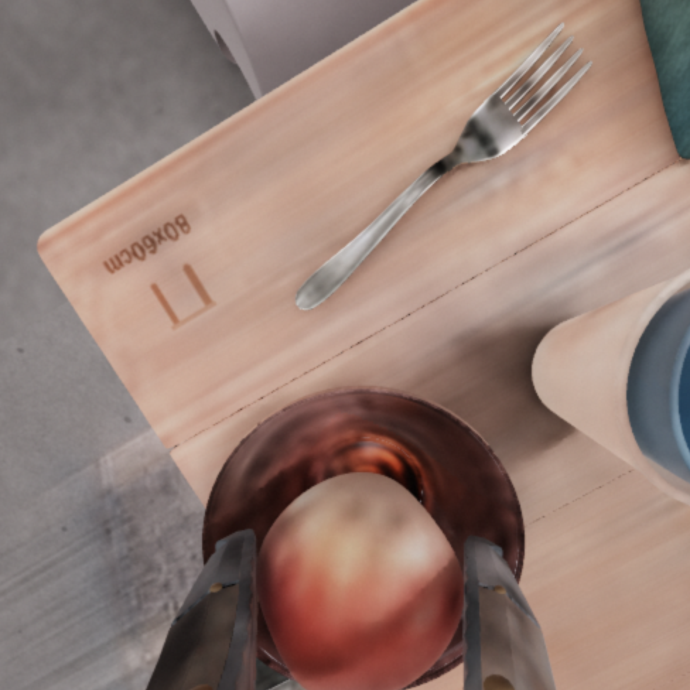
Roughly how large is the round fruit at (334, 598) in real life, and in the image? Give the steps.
True span: about 6.7 cm
Edge pixels: (270, 631), (448, 542)
Apparent span = sqrt((448 - 270)^2 + (631 - 542)^2) = 199 px
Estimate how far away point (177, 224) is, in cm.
19.0
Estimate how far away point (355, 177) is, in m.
0.187
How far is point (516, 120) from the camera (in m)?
0.180
